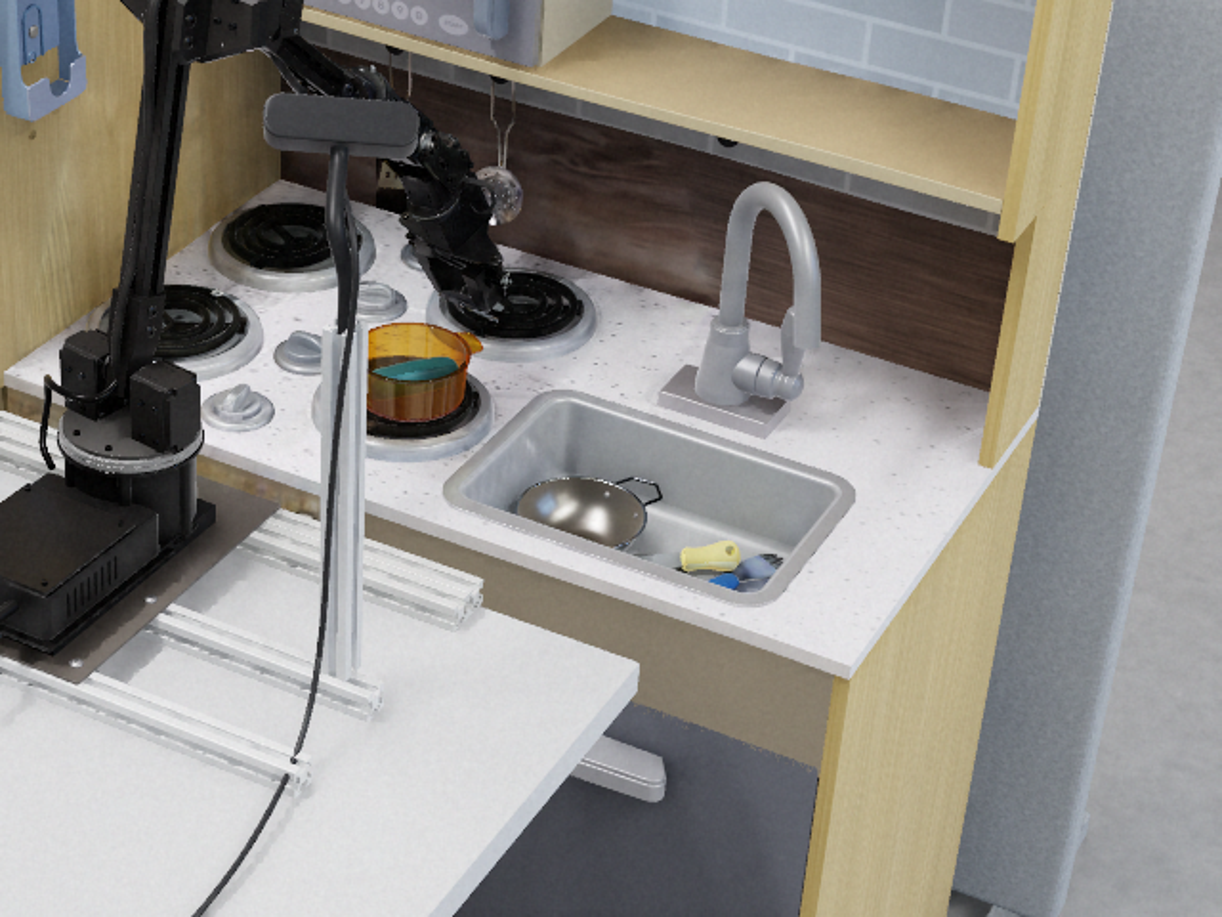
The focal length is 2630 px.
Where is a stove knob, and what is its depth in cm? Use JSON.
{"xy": [243, 396], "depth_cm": 193.4}
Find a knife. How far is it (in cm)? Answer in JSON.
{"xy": [707, 554], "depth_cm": 191.9}
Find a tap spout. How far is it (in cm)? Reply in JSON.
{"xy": [737, 235], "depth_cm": 190.6}
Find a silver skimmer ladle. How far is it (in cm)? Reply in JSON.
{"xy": [501, 220], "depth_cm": 209.8}
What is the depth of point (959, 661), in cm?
204.4
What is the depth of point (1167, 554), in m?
2.954
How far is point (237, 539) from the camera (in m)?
1.768
